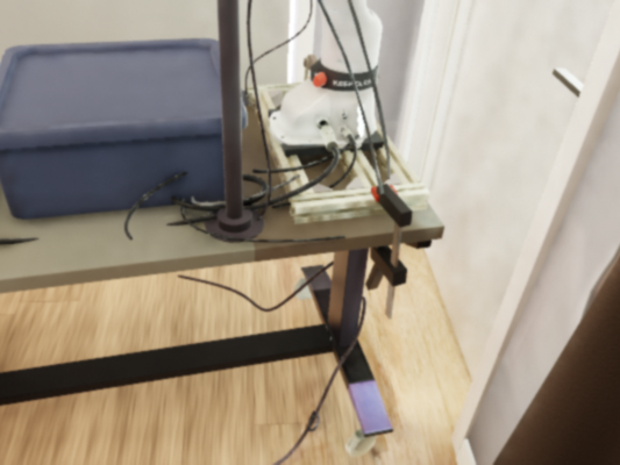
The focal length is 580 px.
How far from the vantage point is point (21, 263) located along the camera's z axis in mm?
899

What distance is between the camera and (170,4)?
1753 mm

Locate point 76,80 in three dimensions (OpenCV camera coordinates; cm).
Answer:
(-43.3, -28.1, 106.2)

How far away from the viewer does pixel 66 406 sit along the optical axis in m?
1.53

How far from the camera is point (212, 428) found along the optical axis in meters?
1.51

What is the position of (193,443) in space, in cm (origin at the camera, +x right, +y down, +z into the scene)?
(-29.8, 54.1, 147.5)

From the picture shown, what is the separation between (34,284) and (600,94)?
90.7 centimetres

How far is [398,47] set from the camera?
75.26 inches

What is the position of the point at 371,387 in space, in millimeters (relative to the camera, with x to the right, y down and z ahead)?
(157, 396, 1481)

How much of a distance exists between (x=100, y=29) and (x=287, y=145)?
39.59 inches

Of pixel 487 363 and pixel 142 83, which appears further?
pixel 487 363

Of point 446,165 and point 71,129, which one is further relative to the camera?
point 446,165

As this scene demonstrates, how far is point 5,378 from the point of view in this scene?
143.9 cm

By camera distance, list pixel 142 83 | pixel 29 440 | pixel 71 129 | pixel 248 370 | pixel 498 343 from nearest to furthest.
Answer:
pixel 71 129
pixel 142 83
pixel 498 343
pixel 29 440
pixel 248 370

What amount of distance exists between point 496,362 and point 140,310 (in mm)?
1090

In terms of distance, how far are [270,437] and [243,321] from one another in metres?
0.41

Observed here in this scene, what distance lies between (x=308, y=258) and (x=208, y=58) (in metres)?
1.01

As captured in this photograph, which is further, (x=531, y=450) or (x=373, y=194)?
(x=373, y=194)

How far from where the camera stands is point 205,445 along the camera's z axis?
1.47 m

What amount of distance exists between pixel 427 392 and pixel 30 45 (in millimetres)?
1314

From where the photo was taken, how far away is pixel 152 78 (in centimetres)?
108.9

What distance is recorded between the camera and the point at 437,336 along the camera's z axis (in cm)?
181.2

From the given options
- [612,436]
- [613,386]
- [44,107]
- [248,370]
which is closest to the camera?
[613,386]
